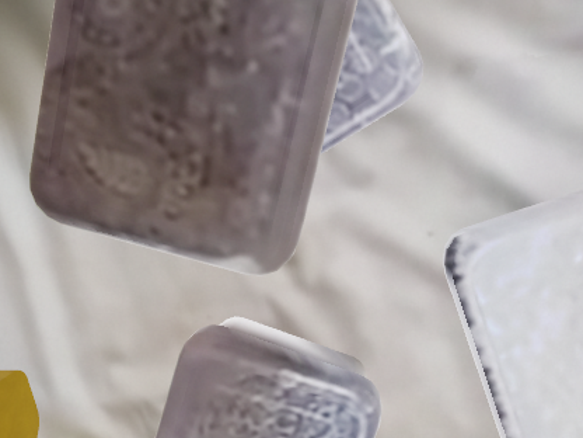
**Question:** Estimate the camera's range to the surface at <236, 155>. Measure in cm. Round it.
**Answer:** 18 centimetres

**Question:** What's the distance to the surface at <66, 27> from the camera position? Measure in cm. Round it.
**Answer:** 17 centimetres

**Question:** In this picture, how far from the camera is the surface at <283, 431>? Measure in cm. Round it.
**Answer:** 24 centimetres

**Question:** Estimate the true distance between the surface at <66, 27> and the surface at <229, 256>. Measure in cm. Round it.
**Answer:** 9 centimetres

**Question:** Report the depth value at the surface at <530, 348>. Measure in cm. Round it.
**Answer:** 22 centimetres

